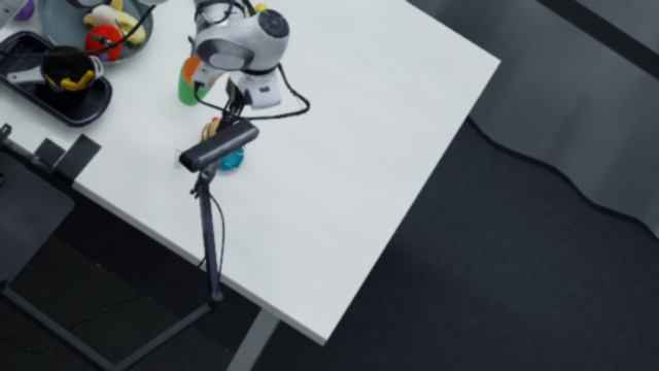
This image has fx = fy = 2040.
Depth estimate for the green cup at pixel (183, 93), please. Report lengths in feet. 14
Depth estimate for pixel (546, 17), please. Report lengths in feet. 17
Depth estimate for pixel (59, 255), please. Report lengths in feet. 16
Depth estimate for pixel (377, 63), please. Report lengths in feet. 15
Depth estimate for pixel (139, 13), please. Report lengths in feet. 14
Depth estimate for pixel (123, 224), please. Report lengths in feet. 17
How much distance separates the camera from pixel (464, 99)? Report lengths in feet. 15
